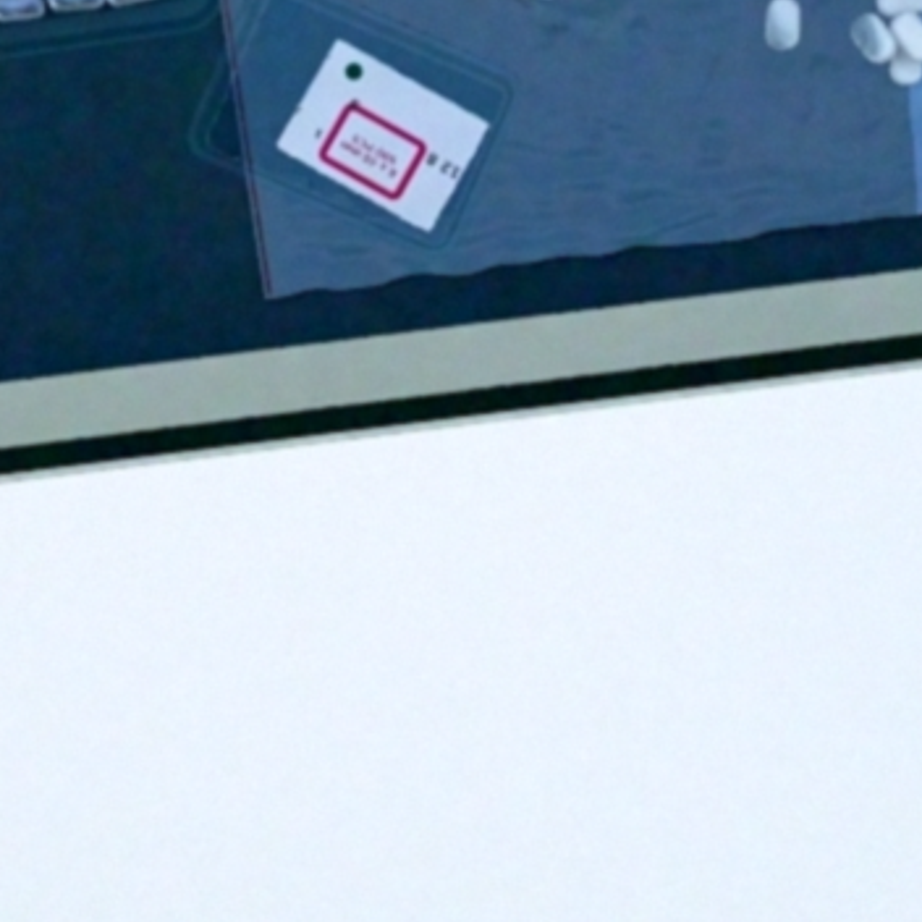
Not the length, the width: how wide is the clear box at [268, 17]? 12 cm
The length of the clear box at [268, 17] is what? 17 cm end to end.
